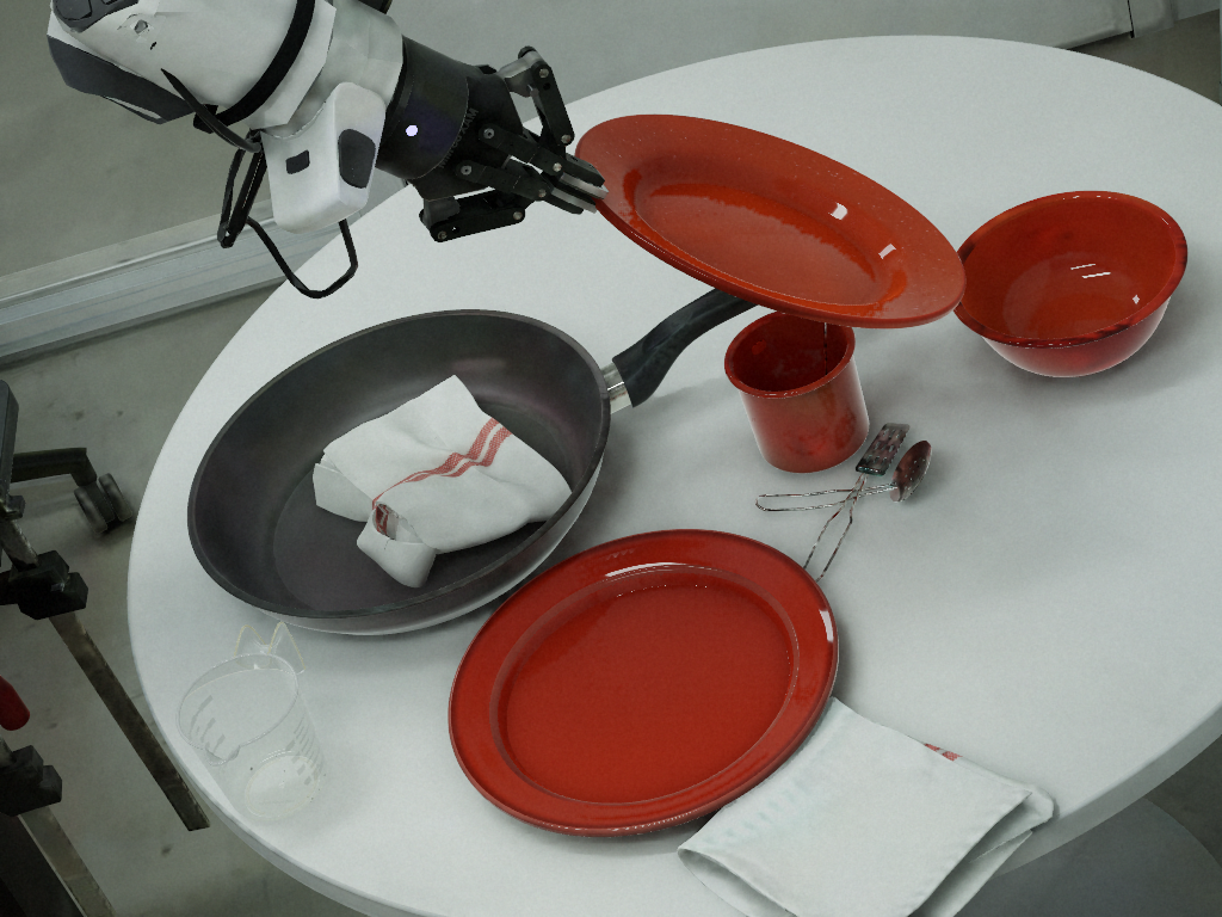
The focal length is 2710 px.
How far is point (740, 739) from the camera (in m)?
1.698
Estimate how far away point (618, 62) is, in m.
3.358
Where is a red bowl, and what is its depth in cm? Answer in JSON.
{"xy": [1061, 256], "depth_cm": 193.6}
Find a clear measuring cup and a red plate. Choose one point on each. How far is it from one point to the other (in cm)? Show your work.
Clear measuring cup: at (265, 737), depth ≈ 170.3 cm
Red plate: at (678, 209), depth ≈ 170.9 cm
Offset across the image ≈ 42.1 cm
Depth offset = 170.9 - 170.3 = 0.6 cm
Distance = √(offset across the image² + depth offset²) = √(42.1² + 0.6²) = 42.1 cm
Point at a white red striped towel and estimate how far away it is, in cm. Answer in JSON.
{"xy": [400, 481], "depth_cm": 193.4}
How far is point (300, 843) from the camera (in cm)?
174.3
